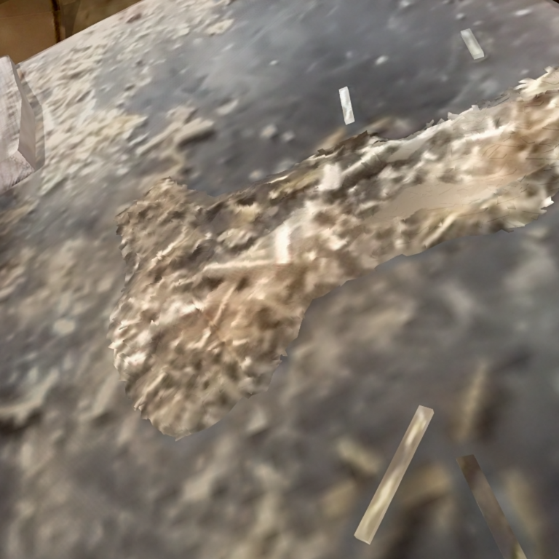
Q: Which is closest to the camera between the surface at [303, 217] and the white chip at pixel [349, 116]?
A: the surface at [303, 217]
Q: Say the depth of the surface at [175, 247]. Spell it out.
A: two hundred thirty-one millimetres
Q: Give me the depth of the surface at [204, 266]. Spell it out.
A: two hundred nineteen millimetres
Q: Can you tell how far the surface at [168, 329] is from the camera? Spell it out.
A: two hundred five millimetres
Q: Please report the distance between the lens and the surface at [442, 140]. Spell it out.
A: two hundred eighteen millimetres
Q: What's the distance to the surface at [154, 328] from the camera position? Spell it out.
A: two hundred seven millimetres
